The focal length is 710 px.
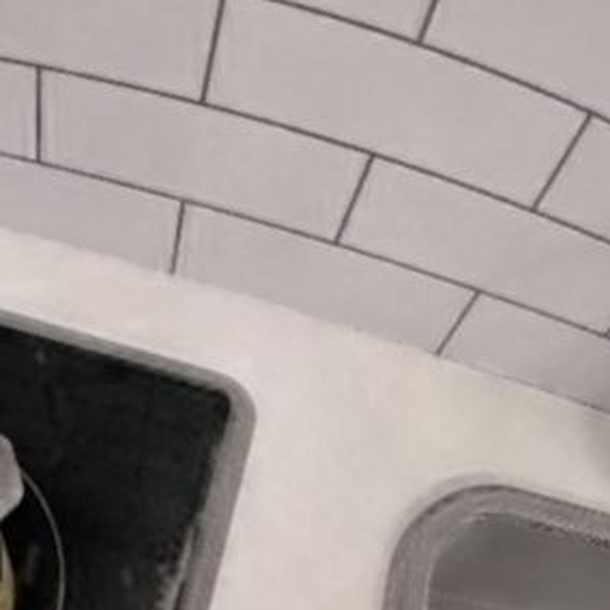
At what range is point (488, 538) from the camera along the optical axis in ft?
0.740

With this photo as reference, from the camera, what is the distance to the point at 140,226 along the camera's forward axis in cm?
23.2

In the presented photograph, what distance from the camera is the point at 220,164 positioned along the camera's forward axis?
0.208 meters

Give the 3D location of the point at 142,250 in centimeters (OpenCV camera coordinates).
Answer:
(-5.5, -1.9, 24.0)

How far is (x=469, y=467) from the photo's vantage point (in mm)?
228

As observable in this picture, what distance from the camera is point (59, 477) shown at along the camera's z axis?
18.3 centimetres

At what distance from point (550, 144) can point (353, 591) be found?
136 mm

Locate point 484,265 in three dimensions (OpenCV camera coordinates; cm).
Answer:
(5.7, -1.3, 22.1)

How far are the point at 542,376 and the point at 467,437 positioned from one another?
4.2 cm

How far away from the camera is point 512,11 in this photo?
0.159 meters

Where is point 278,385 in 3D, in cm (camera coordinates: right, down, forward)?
(-0.9, 2.6, 22.8)

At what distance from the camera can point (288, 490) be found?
0.205 m

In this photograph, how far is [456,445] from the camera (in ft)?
0.761

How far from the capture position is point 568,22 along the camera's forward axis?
15.8cm
